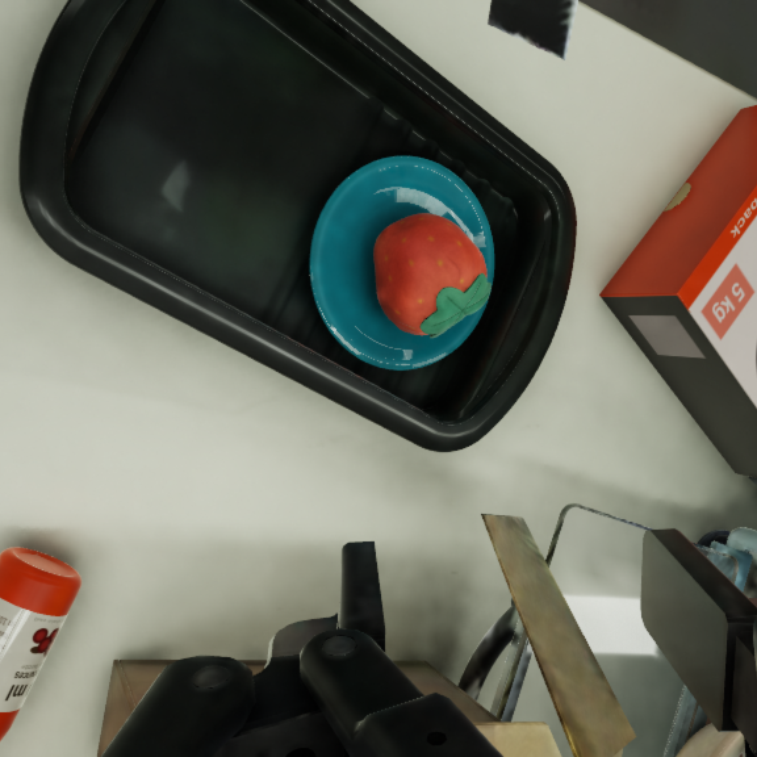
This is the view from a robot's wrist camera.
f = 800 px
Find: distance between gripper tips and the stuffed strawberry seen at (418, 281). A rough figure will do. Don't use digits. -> Nineteen centimetres
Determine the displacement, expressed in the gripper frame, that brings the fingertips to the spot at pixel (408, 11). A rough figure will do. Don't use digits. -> Left: zero centimetres / up: sixteen centimetres / forward: twenty-five centimetres
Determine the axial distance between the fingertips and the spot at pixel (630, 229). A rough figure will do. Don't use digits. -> Thirty centimetres
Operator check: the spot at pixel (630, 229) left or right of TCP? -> Right
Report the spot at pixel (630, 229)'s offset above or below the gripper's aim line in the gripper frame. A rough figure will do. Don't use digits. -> Up: six centimetres
